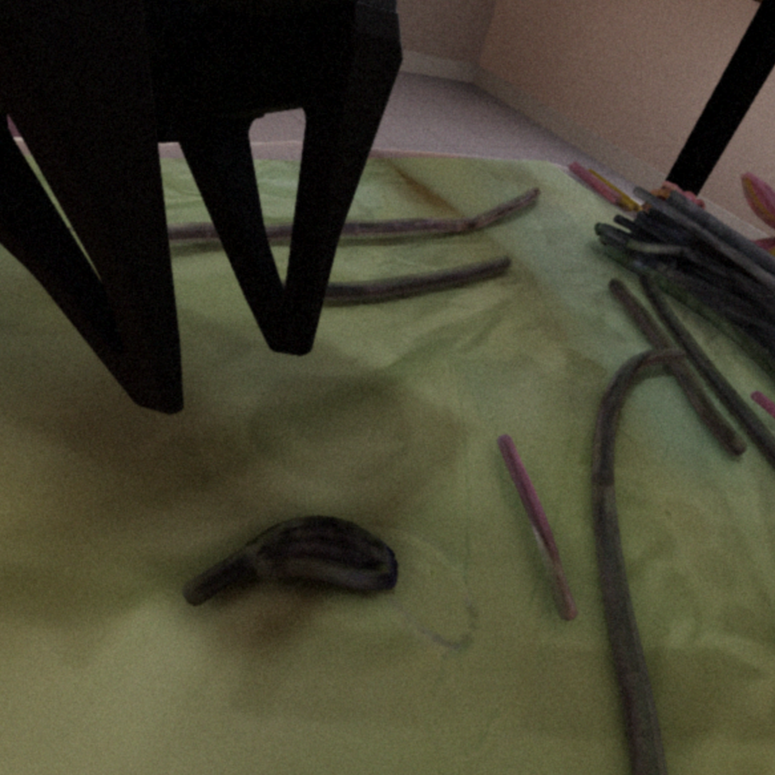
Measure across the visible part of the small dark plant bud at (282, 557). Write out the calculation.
Physical span ≈ 4.7 cm
Opposite edges: (215, 563), (390, 549)
Span in pixels = √((390 − 215)² + (563 − 549)²) = 176 px
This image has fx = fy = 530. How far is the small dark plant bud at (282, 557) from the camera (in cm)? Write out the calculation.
Depth = focal length × physical span / span in pixels = 530 × 4.7 / 176 = 14.2 cm
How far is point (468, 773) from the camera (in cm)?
12.4
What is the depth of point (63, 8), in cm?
6.5
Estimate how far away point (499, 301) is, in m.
0.290
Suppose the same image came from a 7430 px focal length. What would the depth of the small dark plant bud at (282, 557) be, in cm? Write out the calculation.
Depth = focal length × physical span / span in pixels = 7430 × 4.7 / 176 = 198.4 cm
